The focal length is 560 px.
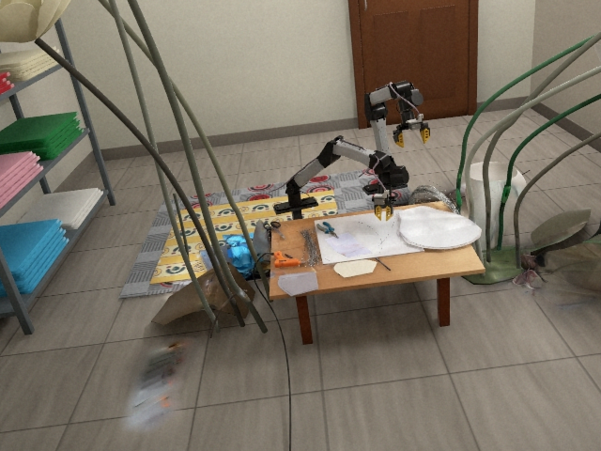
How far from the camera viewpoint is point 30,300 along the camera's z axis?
8.504 feet

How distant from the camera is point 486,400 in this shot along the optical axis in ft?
6.033

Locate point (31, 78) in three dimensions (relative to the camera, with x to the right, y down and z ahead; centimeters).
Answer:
(-136.5, -74.6, 288.5)

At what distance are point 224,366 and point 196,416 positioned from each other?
0.256 metres

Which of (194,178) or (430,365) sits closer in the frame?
(194,178)

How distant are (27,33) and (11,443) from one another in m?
1.365

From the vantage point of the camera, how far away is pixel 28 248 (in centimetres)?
272.5

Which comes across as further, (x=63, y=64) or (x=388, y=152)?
(x=388, y=152)

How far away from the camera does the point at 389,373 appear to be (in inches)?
79.42

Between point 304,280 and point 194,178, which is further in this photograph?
point 304,280

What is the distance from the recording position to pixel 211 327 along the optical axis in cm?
242.0

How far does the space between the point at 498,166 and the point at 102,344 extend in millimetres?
2092

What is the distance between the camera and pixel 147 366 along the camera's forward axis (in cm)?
224.0

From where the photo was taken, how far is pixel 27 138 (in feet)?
9.815

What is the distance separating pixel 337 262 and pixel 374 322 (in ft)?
1.053

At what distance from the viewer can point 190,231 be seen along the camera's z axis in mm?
3251

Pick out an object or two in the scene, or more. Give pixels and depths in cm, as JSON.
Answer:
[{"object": "pale grey sheet", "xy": [290, 281], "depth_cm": 209.8}, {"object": "cream petal", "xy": [344, 272], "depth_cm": 210.4}, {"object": "curved green tube", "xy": [531, 71], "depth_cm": 227.5}, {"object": "large brown leaf", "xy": [178, 304], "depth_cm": 247.7}, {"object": "white board", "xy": [396, 247], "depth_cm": 222.1}]

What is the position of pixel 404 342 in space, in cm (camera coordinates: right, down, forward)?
(40.3, 45.4, 215.7)
